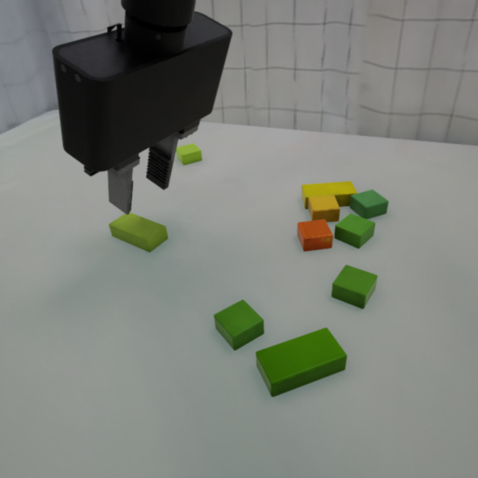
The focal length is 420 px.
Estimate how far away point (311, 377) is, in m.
0.285
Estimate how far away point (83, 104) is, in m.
0.260
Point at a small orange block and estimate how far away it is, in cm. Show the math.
Position in the image: (311, 236)
Opposite edges: (298, 237), (332, 233)
Span in pixels = sqrt((332 - 298)^2 + (237 - 233)^2) = 34 px
True span: about 3.4 cm
Depth = focal length * true span / span in pixels = 420 * 3.4 / 34 = 42.0 cm
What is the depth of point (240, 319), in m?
0.319
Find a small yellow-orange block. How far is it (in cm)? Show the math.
Position in the image: (330, 213)
Opposite edges: (308, 210), (339, 208)
Span in pixels = sqrt((339 - 308)^2 + (210 - 208)^2) = 31 px
True span: about 3.3 cm
Depth = focal length * true span / span in pixels = 420 * 3.3 / 31 = 44.7 cm
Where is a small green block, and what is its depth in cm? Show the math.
Position in the image: (347, 234)
Opposite edges: (338, 223), (371, 237)
Span in pixels = sqrt((371 - 338)^2 + (237 - 223)^2) = 36 px
True span: about 3.5 cm
Depth = focal length * true span / span in pixels = 420 * 3.5 / 36 = 40.8 cm
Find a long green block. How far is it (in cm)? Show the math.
Position in the image: (311, 361)
Opposite edges: (261, 375), (340, 345)
Span in pixels = sqrt((340 - 261)^2 + (375 - 345)^2) = 85 px
True span: about 5.9 cm
Depth = focal length * true span / span in pixels = 420 * 5.9 / 85 = 29.2 cm
